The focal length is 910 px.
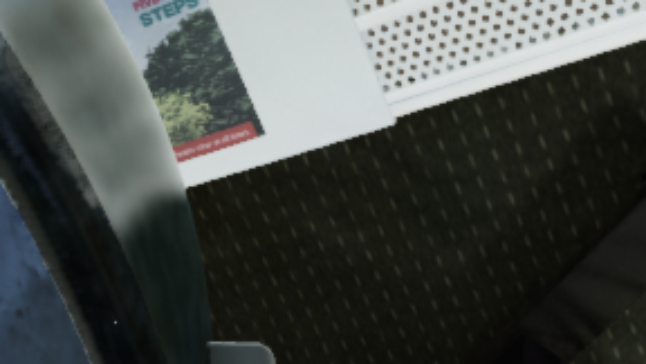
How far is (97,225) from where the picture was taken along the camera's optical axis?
6.2 cm

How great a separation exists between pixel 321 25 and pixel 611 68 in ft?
2.177

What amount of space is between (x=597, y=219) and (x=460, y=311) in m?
0.191

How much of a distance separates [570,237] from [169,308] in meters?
0.992

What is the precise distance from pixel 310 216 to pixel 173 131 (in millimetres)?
708

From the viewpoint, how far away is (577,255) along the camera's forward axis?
3.172 feet

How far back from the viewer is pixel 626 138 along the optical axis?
3.174 ft

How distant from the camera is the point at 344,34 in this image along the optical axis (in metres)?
0.343

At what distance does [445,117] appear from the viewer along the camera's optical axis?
3.260 feet

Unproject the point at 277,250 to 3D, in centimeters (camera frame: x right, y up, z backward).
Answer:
(-5.7, -8.2, -110.5)

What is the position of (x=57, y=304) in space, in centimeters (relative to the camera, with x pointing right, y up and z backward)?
(-3.9, -1.8, -13.0)

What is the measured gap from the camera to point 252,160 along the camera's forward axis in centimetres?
37.2

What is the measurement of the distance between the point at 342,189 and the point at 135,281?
988mm

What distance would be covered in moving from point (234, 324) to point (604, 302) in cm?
44.9

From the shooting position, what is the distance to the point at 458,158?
1.011 metres

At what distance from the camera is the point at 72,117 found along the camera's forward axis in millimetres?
66

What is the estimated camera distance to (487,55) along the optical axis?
346 mm

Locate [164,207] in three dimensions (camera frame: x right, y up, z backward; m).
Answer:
(-0.015, -0.002, -0.083)
